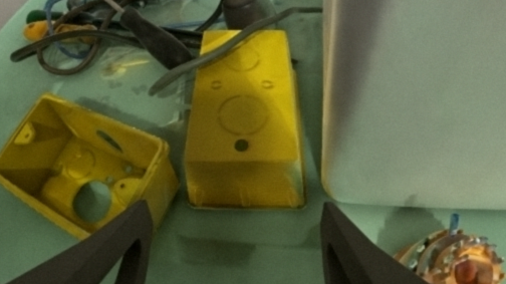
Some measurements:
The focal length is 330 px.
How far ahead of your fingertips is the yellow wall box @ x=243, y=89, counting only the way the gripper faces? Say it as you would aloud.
Eight centimetres

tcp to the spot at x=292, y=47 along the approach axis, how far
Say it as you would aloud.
Eighteen centimetres

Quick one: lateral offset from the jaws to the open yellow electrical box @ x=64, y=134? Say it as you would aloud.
Left by thirteen centimetres

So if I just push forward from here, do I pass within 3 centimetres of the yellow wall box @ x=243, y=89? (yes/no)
Yes

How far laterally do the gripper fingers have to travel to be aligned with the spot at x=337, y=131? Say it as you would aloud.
Right by four centimetres

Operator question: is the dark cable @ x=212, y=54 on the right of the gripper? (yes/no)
No

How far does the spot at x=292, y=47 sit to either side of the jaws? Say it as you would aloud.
Right by four centimetres

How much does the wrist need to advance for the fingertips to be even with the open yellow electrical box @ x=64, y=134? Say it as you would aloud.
Nine centimetres

